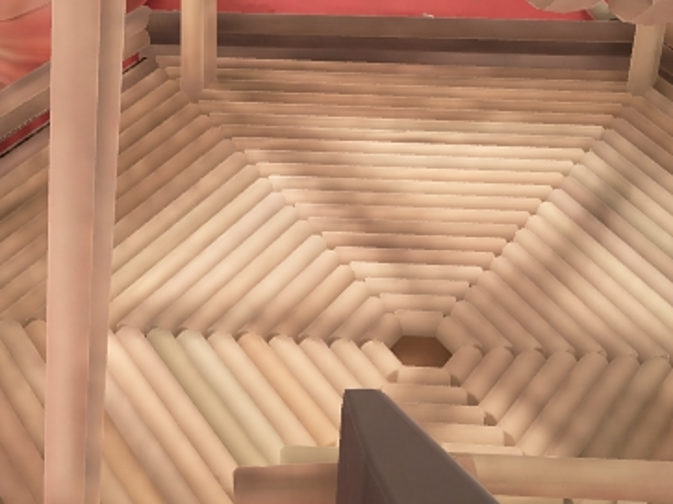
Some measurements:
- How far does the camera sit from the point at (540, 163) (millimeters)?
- Its depth is about 338 millimeters.
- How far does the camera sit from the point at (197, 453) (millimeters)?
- Its depth is about 264 millimeters.
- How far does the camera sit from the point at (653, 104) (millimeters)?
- Its depth is about 362 millimeters.
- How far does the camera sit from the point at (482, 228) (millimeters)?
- Its depth is about 319 millimeters.
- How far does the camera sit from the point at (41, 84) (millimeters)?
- Its depth is about 334 millimeters.
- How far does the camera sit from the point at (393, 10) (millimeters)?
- Its depth is about 410 millimeters.
